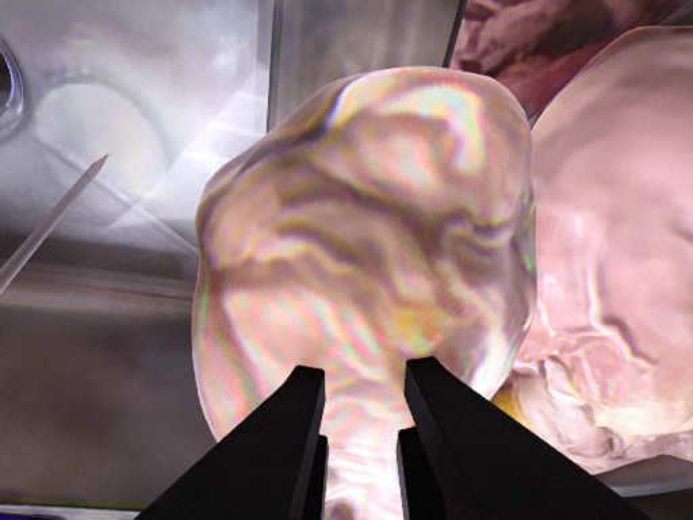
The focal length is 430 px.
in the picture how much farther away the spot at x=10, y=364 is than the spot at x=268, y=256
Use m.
0.26 meters
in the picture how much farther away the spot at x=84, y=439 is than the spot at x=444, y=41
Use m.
0.20 meters
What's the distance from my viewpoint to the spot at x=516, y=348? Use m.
0.10 meters
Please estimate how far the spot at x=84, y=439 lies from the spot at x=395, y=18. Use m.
0.35 meters
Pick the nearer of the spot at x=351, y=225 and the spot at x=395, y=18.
The spot at x=351, y=225
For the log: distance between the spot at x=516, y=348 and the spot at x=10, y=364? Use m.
0.40 meters
